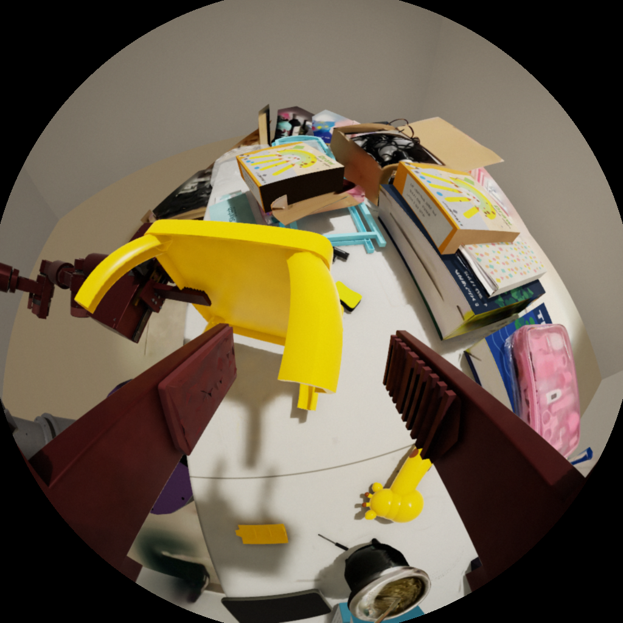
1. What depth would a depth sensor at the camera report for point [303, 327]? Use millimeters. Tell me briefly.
About 87 millimeters.
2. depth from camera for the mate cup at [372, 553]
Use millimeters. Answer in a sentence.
The depth is 151 millimeters.
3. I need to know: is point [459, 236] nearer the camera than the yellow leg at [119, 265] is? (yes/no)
No
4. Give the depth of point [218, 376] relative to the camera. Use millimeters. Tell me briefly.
Roughly 63 millimeters.
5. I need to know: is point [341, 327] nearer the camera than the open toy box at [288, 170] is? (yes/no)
Yes
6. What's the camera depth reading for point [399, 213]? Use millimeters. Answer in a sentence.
It's roughly 370 millimeters from the lens.
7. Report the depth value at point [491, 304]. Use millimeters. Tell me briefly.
Roughly 265 millimeters.
